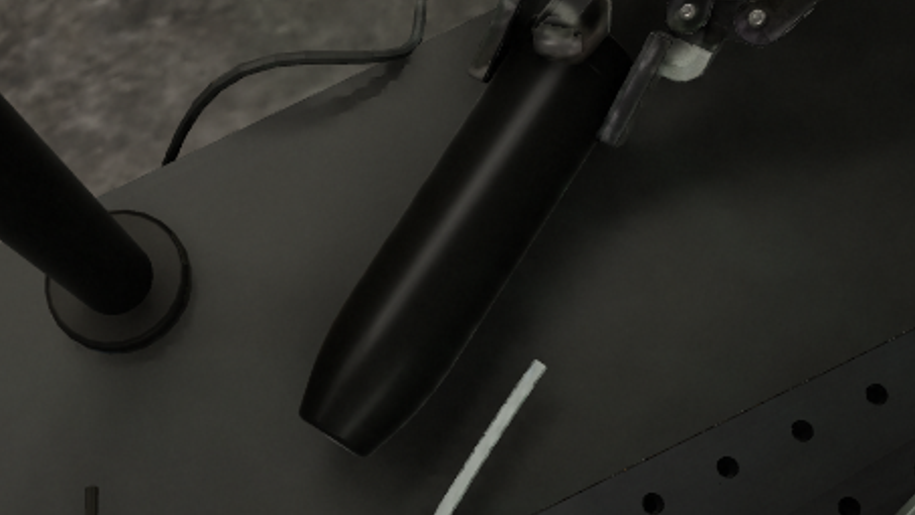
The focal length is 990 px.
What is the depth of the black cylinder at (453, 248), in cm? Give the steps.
Real span: about 15.0 cm
Endpoints: (330, 438), (609, 9)
Span in pixels = sqrt((609 - 330)^2 + (438 - 9)^2) = 512 px
Depth = focal length * real span / span in pixels = 990 * 15.0 / 512 = 29.0 cm
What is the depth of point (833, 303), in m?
0.324
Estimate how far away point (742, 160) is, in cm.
33.9
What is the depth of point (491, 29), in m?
0.312
